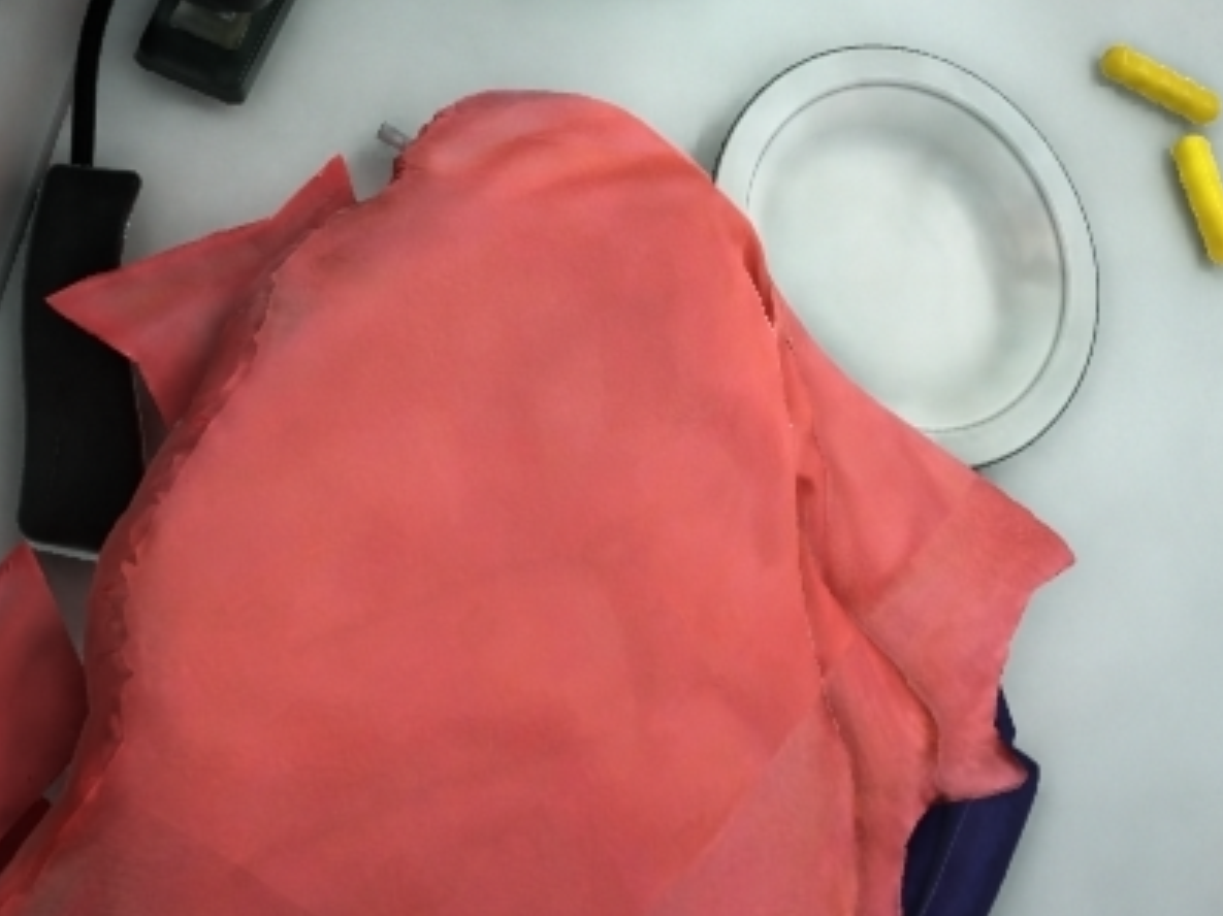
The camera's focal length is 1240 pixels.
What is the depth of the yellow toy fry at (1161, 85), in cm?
51.3
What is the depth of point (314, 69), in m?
0.398
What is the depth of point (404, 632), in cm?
29.1
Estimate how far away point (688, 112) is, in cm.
43.7
